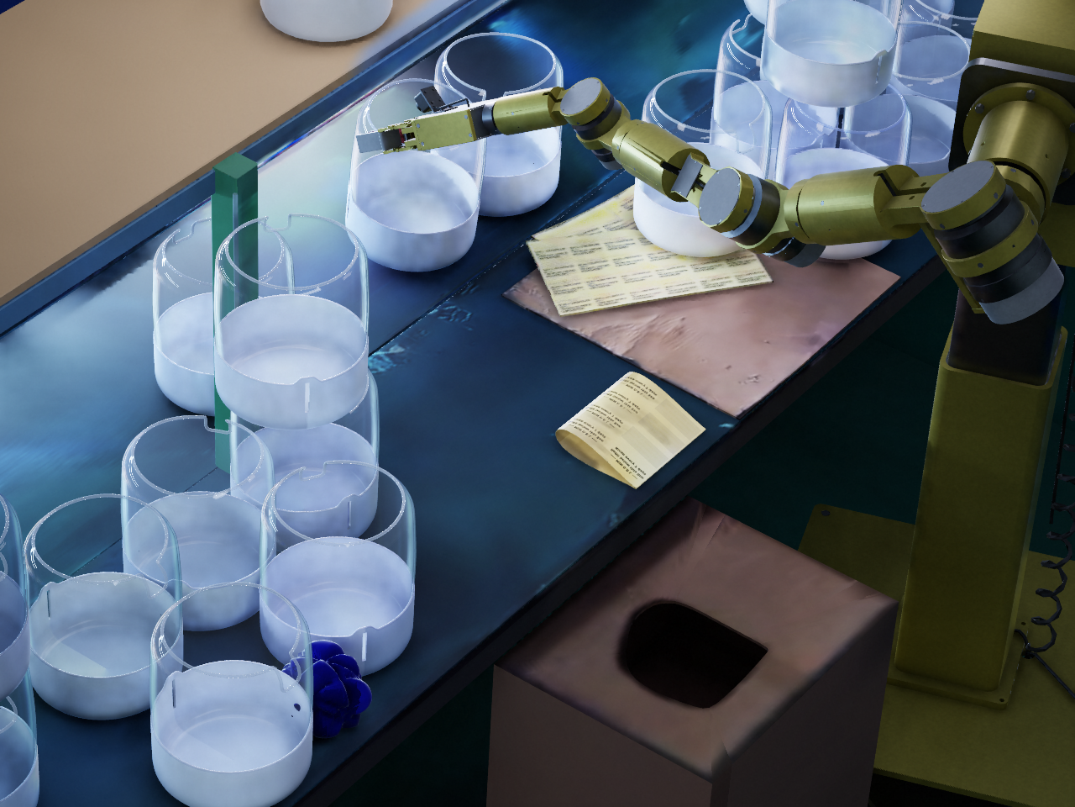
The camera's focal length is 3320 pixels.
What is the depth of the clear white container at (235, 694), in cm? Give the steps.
Actual size ≈ 17.4 cm
Endpoints: (149, 694), (313, 694)
Size in pixels = 313 − 149 = 164 px
Depth = focal length × actual size ÷ size in pixels = 3320 × 17.4 ÷ 164 = 352.2 cm
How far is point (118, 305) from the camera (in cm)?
427.8
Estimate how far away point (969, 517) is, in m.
4.26
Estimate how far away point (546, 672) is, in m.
3.90
